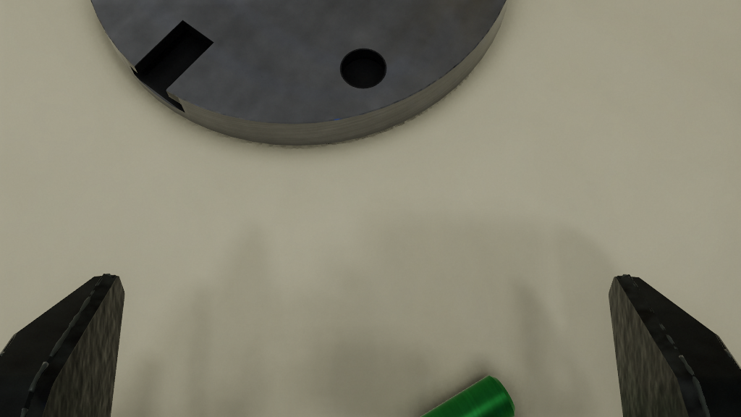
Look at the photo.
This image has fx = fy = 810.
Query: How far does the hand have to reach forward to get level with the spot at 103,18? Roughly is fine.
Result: 12 cm.
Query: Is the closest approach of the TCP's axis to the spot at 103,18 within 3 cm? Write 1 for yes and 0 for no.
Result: 0
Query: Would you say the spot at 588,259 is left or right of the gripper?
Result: Right.
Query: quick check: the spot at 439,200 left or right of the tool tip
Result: Right.
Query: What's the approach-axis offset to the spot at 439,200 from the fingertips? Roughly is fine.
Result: 8 cm.
